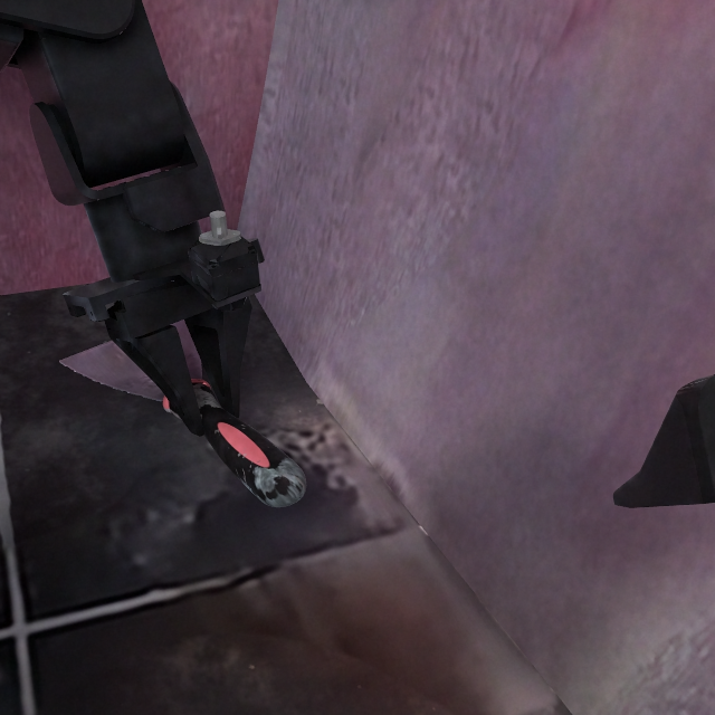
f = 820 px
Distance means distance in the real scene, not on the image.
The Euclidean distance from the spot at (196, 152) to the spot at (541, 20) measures 191 millimetres.
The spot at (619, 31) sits 360 millimetres from the camera.
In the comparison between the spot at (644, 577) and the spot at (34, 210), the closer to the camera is the spot at (644, 577).
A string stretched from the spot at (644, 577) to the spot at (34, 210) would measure 496 millimetres.
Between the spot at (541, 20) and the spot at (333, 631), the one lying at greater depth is the spot at (333, 631).
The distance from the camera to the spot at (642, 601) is 412 millimetres.
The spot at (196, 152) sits 444 millimetres from the camera.
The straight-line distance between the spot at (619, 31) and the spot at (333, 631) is 352 millimetres.
